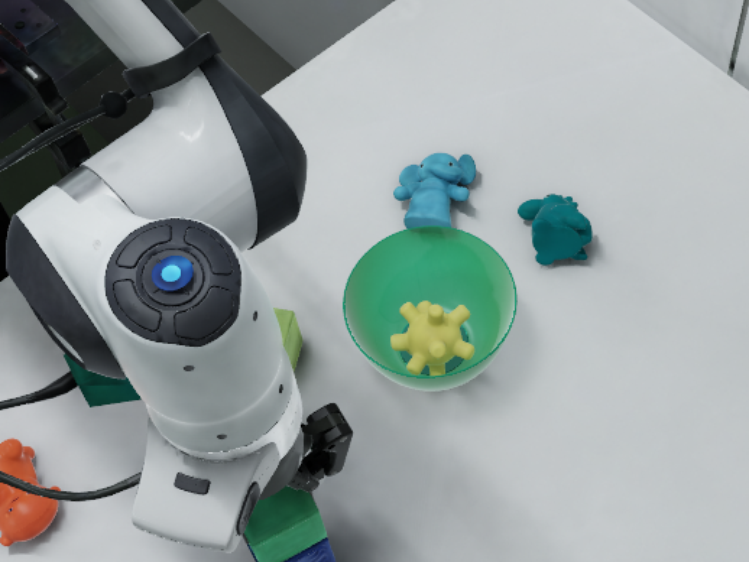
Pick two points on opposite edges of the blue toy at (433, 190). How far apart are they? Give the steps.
Actual size ~ 7.0 cm
Endpoints: (395, 190), (468, 190)
Size in pixels = 468 - 395 = 73 px
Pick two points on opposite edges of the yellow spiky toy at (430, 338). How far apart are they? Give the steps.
Actual size ~ 6.3 cm
Endpoints: (390, 338), (462, 338)
Size in pixels = 462 - 390 = 72 px
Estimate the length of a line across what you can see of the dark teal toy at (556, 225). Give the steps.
Actual size ~ 6.3 cm
Endpoints: (546, 196), (568, 257)
Size in pixels = sqrt((568 - 546)**2 + (257 - 196)**2) = 65 px
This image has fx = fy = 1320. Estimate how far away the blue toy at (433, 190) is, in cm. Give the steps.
Depth = focal length * actual size / size in pixels = 1320 * 7.0 / 73 = 126.6 cm
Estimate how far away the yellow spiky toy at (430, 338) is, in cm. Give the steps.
Depth = focal length * actual size / size in pixels = 1320 * 6.3 / 72 = 115.5 cm
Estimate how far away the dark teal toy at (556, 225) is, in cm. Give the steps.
Depth = focal length * actual size / size in pixels = 1320 * 6.3 / 65 = 127.9 cm
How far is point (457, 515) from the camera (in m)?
1.118
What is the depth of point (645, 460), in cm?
113.8
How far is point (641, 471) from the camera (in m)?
1.133
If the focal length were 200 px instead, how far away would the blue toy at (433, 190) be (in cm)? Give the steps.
Depth = focal length * actual size / size in pixels = 200 * 7.0 / 73 = 19.2 cm
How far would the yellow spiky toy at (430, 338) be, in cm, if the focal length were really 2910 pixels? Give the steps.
Depth = focal length * actual size / size in pixels = 2910 * 6.3 / 72 = 254.6 cm
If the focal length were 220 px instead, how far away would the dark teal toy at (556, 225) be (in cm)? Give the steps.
Depth = focal length * actual size / size in pixels = 220 * 6.3 / 65 = 21.3 cm
